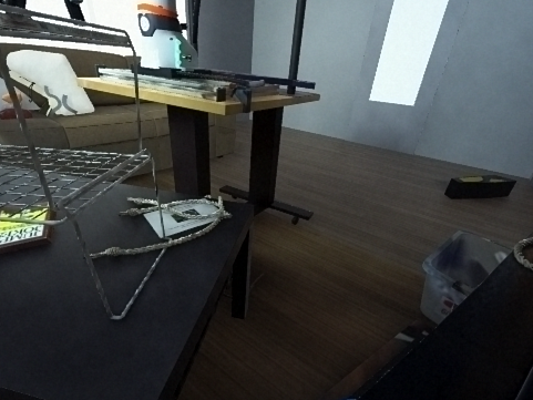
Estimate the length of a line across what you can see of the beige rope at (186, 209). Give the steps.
Real span ≈ 14.6 cm
Opposite edges: (166, 209), (222, 209)
Span in the image = 222 − 166 = 56 px
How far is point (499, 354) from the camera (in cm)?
29.5
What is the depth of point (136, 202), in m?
0.69
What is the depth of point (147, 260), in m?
0.51
